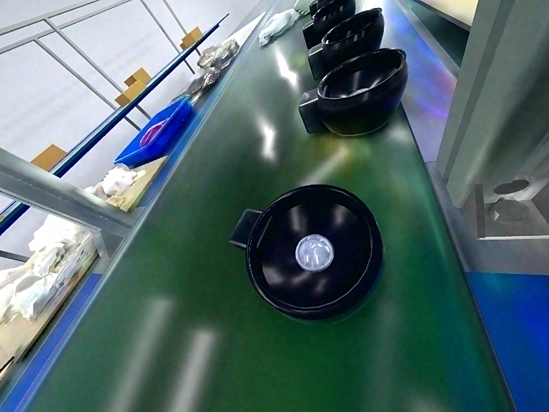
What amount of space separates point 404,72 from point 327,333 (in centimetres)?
20.3

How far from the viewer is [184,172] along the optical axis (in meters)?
0.35

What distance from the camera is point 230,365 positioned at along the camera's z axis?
0.418ft

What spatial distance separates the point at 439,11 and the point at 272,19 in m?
0.63

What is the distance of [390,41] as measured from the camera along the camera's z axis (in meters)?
0.26

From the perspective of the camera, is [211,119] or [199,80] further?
[199,80]

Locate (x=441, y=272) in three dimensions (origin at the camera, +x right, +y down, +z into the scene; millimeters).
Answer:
(95, 38, 104)

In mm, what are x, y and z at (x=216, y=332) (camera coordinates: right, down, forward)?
(-46, 100, 145)

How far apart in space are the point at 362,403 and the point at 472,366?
53mm

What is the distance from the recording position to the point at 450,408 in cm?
7.9

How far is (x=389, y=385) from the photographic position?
0.295 ft

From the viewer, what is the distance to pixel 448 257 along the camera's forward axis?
10.6 centimetres

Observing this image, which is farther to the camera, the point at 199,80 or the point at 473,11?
the point at 199,80

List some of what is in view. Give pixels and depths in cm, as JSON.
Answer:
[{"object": "light tan board", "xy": [18, 325], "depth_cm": 28.9}, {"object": "blue bin", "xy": [181, 109], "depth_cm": 55.1}]

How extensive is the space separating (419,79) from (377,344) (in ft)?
0.80

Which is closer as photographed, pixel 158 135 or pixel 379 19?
pixel 379 19

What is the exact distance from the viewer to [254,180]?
0.767ft

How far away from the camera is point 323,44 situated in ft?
0.84
